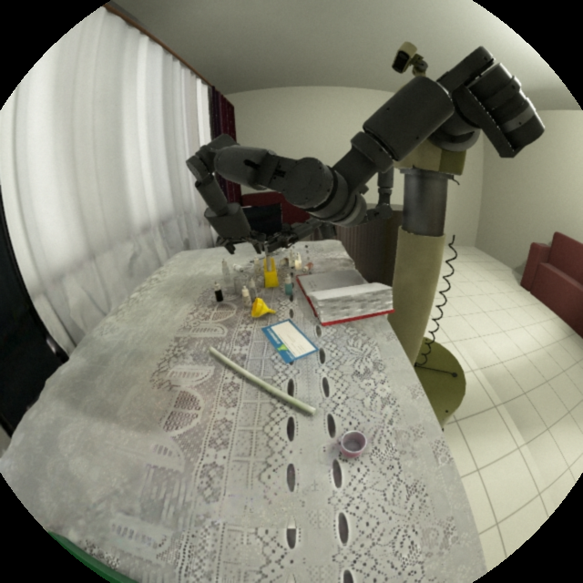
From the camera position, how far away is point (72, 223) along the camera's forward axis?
1.915 ft

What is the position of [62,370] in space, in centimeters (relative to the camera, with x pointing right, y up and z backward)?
(-64.8, -22.3, -41.6)

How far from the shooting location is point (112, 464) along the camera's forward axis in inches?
9.46

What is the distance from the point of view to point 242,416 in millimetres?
359

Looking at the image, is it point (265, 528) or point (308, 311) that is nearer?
point (265, 528)

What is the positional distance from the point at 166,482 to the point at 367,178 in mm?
523

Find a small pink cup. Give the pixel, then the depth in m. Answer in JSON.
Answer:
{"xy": [359, 442], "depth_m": 0.295}

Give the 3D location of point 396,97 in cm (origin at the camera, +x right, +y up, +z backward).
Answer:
(13.3, 24.5, -20.7)

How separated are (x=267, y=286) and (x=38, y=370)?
2.910 feet

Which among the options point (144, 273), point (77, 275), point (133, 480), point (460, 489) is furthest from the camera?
point (144, 273)

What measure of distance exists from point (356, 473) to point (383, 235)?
1.823 metres

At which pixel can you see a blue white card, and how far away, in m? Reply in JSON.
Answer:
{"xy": [288, 341], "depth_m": 0.533}

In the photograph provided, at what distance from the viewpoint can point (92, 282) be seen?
711mm

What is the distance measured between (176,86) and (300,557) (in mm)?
2284

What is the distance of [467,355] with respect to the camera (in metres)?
1.329

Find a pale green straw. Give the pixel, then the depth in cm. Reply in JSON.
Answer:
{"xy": [286, 396], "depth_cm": 38.2}

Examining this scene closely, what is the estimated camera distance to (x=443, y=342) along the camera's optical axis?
1.500 metres

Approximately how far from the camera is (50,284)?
49.4 centimetres

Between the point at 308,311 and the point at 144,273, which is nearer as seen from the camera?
the point at 308,311

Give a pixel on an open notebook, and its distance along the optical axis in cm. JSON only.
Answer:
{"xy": [348, 290], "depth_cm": 62.8}

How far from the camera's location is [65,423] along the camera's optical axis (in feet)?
0.923
